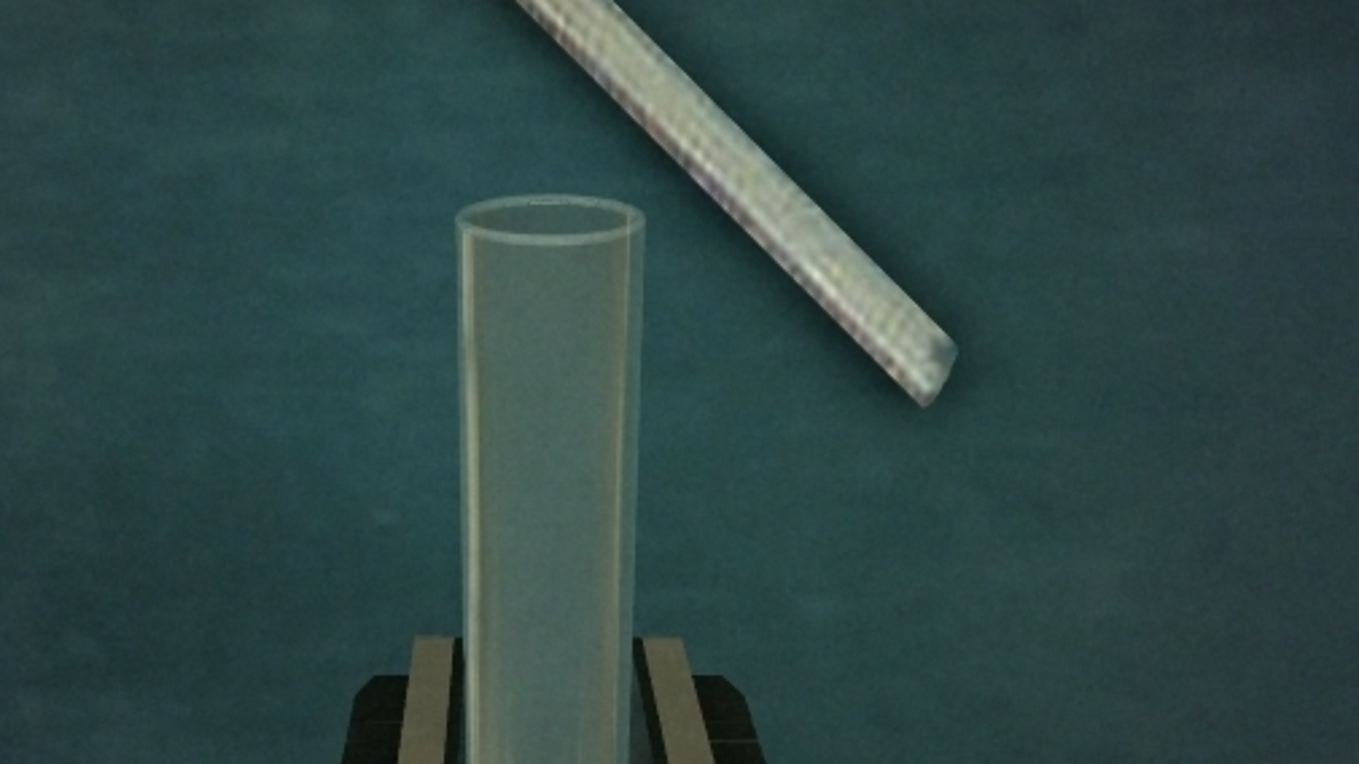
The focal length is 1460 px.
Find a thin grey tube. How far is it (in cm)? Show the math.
Pixel: (892, 310)
Edge pixels: (667, 152), (715, 105)
Apparent span = √((715 − 667)² + (152 − 105)²) = 67 px
Real span ≈ 1.4 cm
Depth = focal length × real span / apparent span = 1460 × 1.4 / 67 = 30.5 cm
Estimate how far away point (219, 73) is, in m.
0.339
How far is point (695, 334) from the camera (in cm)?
32.6
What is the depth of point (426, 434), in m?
0.345
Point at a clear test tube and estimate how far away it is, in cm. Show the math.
Pixel: (553, 480)
Edge pixels: (463, 582), (635, 582)
Apparent span = 635 − 463 = 172 px
Real span ≈ 2.0 cm
Depth = focal length × real span / apparent span = 1460 × 2.0 / 172 = 17.0 cm
